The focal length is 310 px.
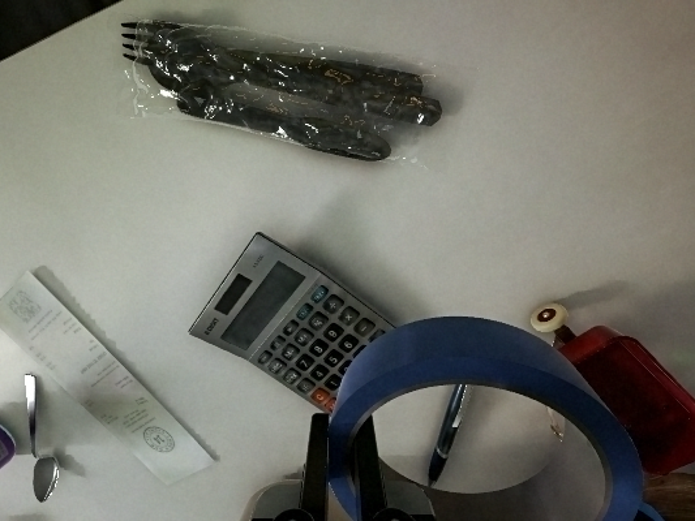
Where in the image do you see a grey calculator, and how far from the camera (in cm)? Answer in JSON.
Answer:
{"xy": [296, 308], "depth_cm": 21.7}

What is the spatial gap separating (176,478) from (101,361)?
15.2 centimetres

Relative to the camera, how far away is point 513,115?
17.7cm

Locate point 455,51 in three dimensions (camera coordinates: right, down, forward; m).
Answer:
(0.059, -0.115, 0.171)

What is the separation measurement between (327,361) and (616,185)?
0.213m

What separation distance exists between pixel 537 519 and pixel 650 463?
0.153 m

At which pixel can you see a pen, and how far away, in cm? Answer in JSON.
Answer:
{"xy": [455, 407], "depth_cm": 23.3}

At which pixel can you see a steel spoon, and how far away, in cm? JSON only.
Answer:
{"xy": [43, 489], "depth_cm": 33.5}

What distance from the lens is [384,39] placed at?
0.173 m

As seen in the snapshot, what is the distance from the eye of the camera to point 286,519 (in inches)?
2.87

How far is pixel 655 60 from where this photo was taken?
0.162 meters

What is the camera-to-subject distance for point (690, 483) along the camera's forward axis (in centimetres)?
19.7

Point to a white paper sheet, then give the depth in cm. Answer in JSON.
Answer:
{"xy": [30, 309], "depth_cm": 26.8}

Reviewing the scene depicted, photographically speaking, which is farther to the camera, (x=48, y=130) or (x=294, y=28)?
(x=48, y=130)

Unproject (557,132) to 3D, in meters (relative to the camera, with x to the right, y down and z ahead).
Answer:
(0.119, -0.073, 0.178)

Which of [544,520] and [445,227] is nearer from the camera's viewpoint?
[544,520]

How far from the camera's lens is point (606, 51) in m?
0.163

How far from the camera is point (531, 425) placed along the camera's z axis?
244 mm

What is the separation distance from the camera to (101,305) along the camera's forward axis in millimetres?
259

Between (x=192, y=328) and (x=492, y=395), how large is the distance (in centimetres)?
23.2

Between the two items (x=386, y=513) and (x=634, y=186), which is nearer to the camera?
(x=386, y=513)
